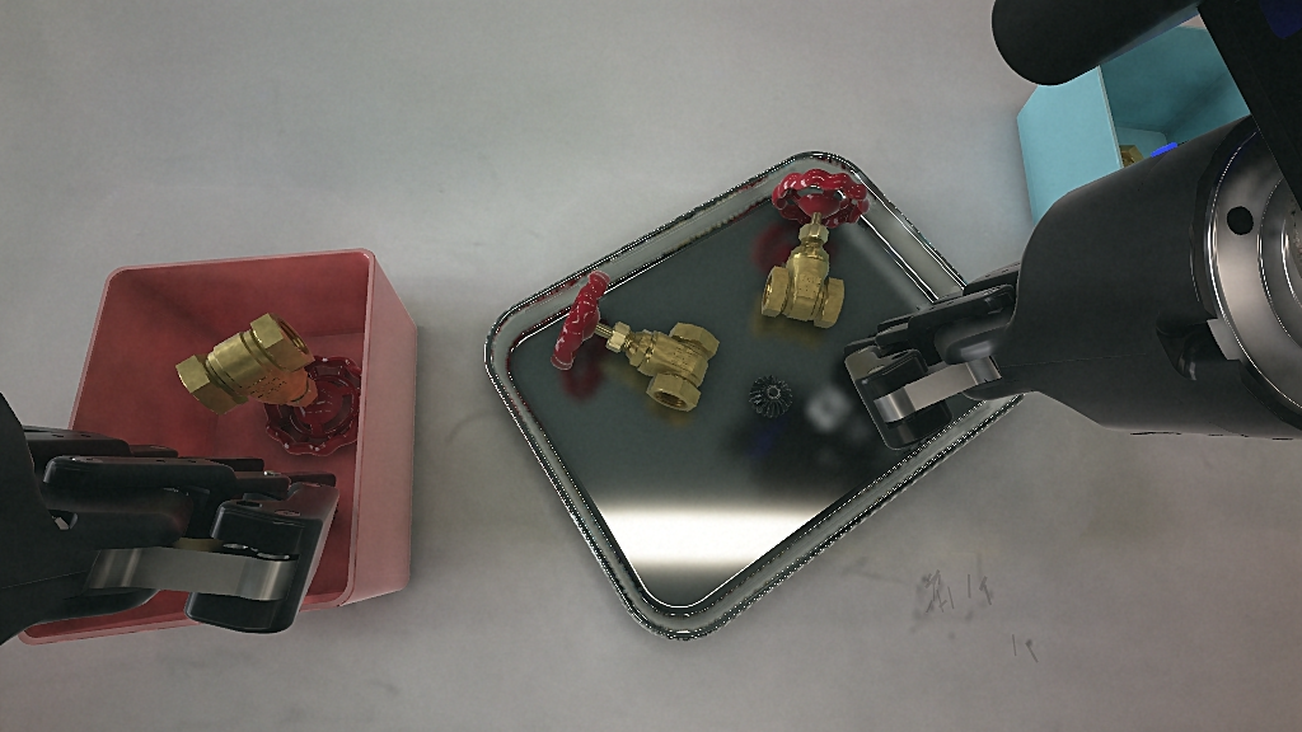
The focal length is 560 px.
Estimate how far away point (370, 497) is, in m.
0.21
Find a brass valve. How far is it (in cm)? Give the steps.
Position in the image: (694, 346)
Endpoints: (567, 315), (707, 366)
Span in pixels = √((707 - 567)² + (366 - 315)²) = 149 px
Physical span ≈ 7.2 cm
Depth = focal length · physical span / span in pixels = 560 · 7.2 / 149 = 27.1 cm
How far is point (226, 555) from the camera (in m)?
0.13
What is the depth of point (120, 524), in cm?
11.8
